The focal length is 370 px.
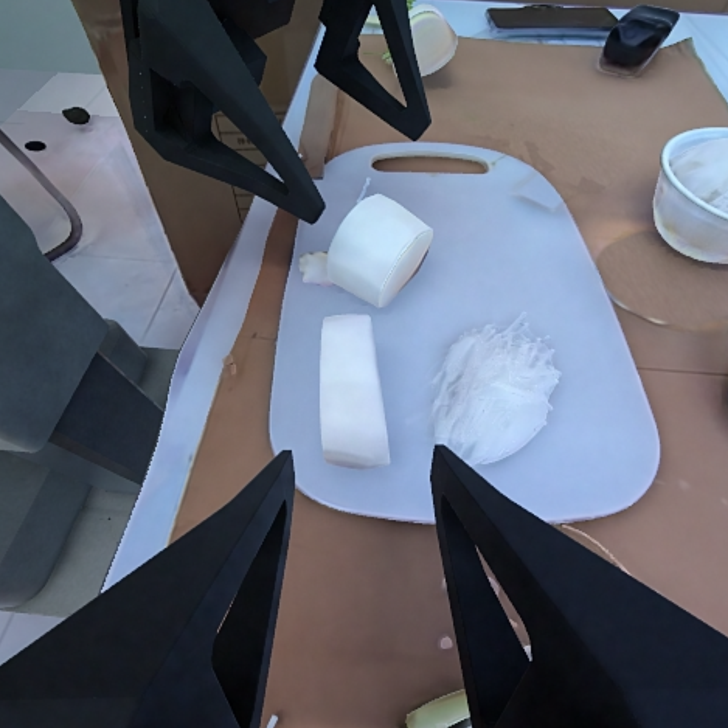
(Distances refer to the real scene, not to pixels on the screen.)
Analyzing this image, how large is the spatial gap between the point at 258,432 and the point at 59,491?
0.60 m

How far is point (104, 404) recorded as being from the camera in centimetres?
46.5

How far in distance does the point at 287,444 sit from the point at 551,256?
0.728ft

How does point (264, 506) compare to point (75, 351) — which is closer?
point (264, 506)

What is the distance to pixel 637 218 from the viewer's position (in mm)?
299

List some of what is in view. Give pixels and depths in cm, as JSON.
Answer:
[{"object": "thick white radish chunk", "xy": [345, 412], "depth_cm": 14.7}]

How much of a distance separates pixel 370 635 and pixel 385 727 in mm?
30

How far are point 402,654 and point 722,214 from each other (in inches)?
11.96

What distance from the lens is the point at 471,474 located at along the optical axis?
86mm

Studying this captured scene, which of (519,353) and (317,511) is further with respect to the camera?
(519,353)

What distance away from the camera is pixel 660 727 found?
1.28 inches

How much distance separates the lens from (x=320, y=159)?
318mm

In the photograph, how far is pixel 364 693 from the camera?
5.41 inches

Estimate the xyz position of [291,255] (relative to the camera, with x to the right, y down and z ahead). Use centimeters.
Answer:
(-5.3, -7.6, 27.1)

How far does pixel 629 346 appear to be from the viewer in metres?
0.23

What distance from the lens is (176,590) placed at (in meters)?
0.05

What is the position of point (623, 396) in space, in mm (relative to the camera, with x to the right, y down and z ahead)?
(145, 20, 205)

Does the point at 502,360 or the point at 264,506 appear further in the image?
the point at 502,360
